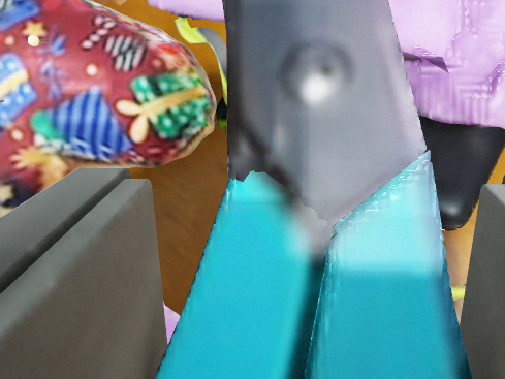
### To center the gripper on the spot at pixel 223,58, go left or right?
left

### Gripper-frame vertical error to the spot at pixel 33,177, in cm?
down 1.4 centimetres

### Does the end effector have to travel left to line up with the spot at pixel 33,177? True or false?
true

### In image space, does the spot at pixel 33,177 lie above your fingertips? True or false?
true

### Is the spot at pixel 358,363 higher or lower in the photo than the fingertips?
lower

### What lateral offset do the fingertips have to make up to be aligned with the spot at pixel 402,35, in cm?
right 2.3 centimetres

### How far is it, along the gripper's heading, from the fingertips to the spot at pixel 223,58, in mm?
approx. 107 millimetres

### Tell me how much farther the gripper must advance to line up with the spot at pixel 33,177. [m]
approx. 0.082 metres

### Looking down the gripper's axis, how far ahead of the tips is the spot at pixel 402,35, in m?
approx. 0.079 metres

